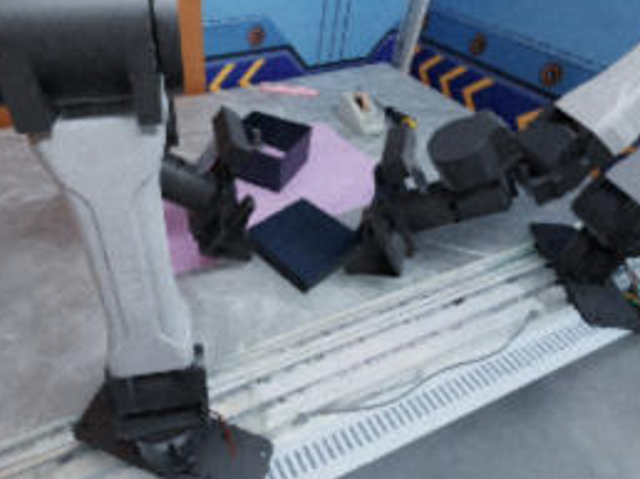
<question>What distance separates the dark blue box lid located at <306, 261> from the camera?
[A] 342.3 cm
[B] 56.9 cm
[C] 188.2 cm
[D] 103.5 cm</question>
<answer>B</answer>
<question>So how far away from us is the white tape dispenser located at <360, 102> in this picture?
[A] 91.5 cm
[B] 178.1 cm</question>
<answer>A</answer>
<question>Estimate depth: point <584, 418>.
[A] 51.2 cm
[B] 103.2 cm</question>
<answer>A</answer>
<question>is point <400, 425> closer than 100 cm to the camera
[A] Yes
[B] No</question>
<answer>A</answer>
